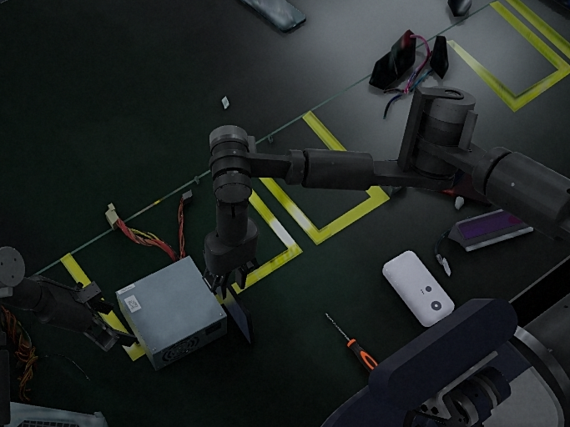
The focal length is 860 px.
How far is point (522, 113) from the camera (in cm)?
190.6
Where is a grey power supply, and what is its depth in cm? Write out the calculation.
Pixel: (164, 298)
Edges: (117, 298), (190, 256)
Apparent span = sqrt((190 - 117)**2 + (298 - 256)**2) = 84 px
Real span ~ 15.4 cm
Depth = focal length * real span / apparent span = 860 * 15.4 / 84 = 157.7 cm
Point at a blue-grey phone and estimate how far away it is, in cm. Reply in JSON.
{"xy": [242, 317], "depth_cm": 156.7}
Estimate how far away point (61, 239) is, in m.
1.671
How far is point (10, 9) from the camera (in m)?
1.881
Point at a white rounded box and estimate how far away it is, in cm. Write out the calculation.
Pixel: (427, 298)
Edges: (403, 300), (433, 277)
Apparent span = sqrt((433 - 403)**2 + (300 - 277)**2) = 38 px
Real span ~ 7.6 cm
Depth = focal length * real span / apparent span = 860 * 7.6 / 38 = 172.0 cm
